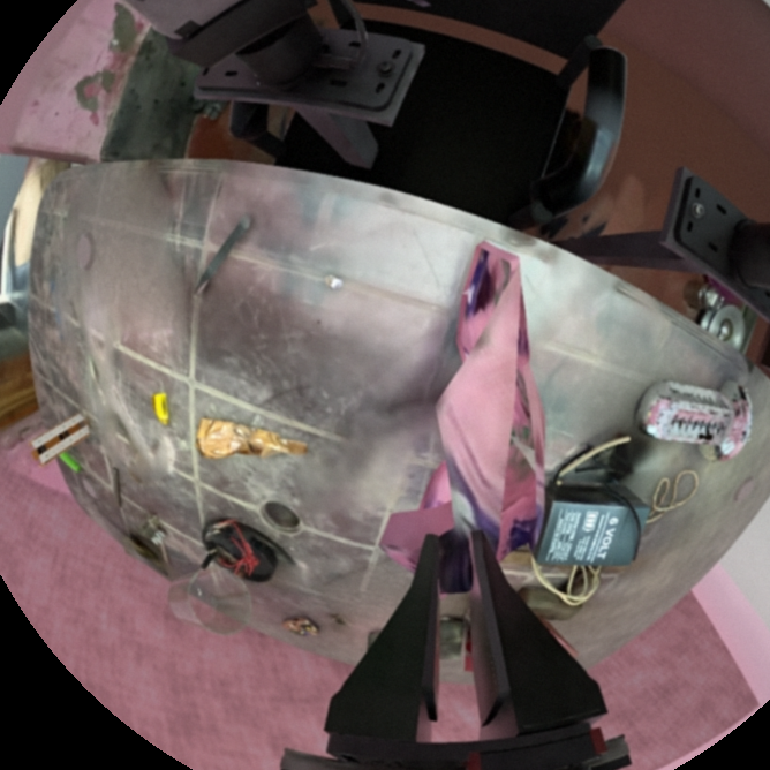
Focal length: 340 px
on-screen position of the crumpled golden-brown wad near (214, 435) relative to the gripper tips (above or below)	above
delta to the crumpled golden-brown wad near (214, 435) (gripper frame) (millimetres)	234 left / 49 down / 169 forward
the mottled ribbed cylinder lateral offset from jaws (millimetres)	279 right
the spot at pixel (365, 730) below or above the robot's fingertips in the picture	below
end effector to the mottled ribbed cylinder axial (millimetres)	138
